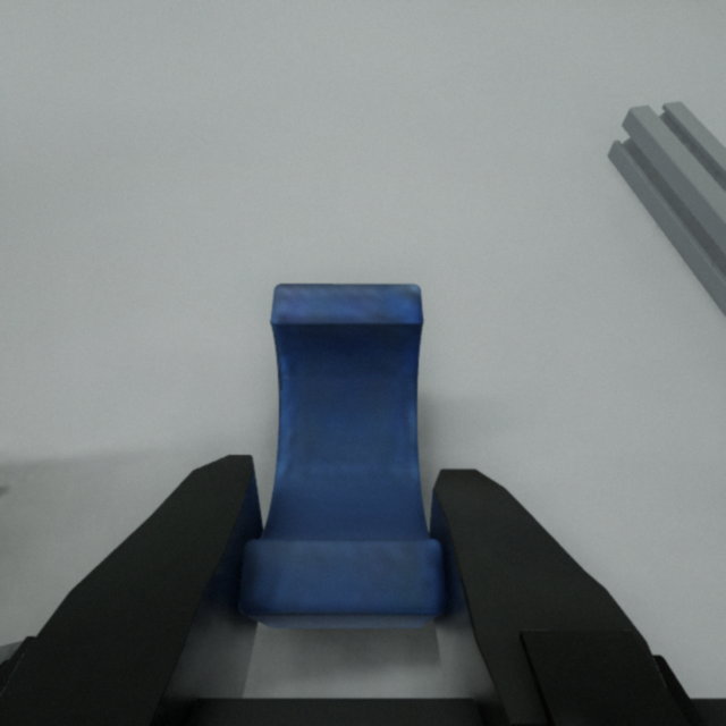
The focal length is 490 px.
How far is the blue block at (348,348) to pixel (268,224)? I need it in m. Format: JSON
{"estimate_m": 0.091}
Range to the blue block at (348,348)? I need it in m. Format: JSON
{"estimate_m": 0.098}
Give me the range from the camera to pixel (575,550). I need it in m. Format: JSON
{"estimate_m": 0.113}
Find the distance between pixel (242,183) and the camera. I need it in m. Format: JSON
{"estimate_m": 0.183}
For pixel (278,242) and pixel (64,458), how much farther from the camera is the first? I need it in m. Format: JSON
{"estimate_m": 0.041}
What's the camera's distance to pixel (268,224)? I need it in m. Format: JSON
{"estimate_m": 0.171}
Estimate the extra distance from the camera to pixel (77,441) compared with pixel (657,632). I need it in m. Format: JSON
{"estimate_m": 0.024}
Pixel (657,632) is how far from pixel (242,183)? I need it in m. Format: JSON
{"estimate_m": 0.183}
